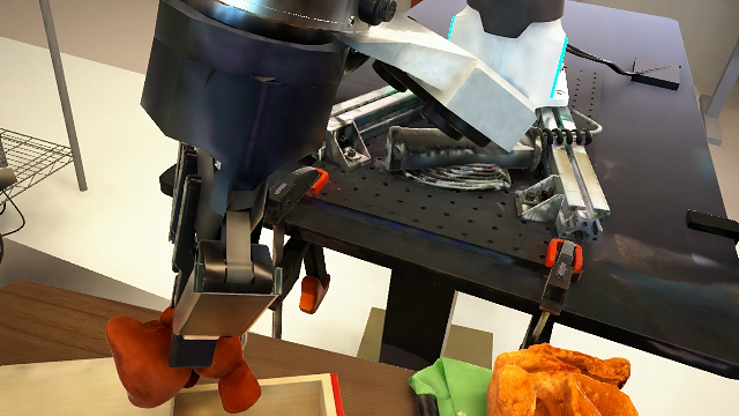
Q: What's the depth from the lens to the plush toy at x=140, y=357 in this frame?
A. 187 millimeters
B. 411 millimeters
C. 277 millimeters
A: C. 277 millimeters
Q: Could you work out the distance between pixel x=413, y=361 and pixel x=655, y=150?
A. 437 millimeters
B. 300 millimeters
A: A. 437 millimeters
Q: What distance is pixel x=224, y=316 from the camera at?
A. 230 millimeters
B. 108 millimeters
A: A. 230 millimeters
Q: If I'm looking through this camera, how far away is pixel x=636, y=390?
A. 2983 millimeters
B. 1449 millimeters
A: B. 1449 millimeters
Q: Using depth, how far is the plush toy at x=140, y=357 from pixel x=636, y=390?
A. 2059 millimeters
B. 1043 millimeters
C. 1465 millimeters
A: C. 1465 millimeters
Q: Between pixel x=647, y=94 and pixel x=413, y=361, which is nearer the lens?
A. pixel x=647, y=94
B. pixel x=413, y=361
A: B. pixel x=413, y=361
